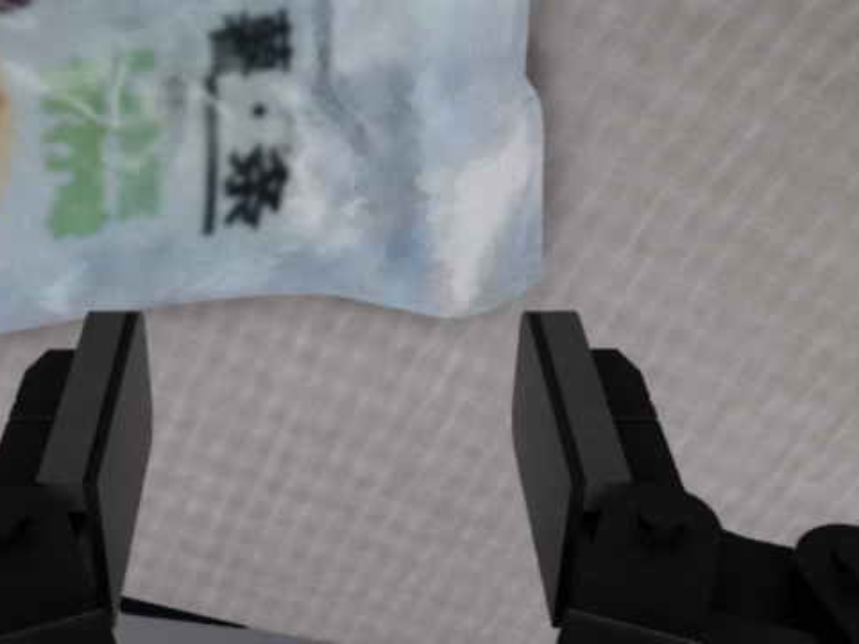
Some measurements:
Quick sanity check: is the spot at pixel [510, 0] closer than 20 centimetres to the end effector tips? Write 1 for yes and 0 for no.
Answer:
1
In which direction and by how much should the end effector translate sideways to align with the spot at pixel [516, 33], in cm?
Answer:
4.0 centimetres to the right.
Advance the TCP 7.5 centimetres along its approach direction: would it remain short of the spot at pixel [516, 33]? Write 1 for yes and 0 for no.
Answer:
1
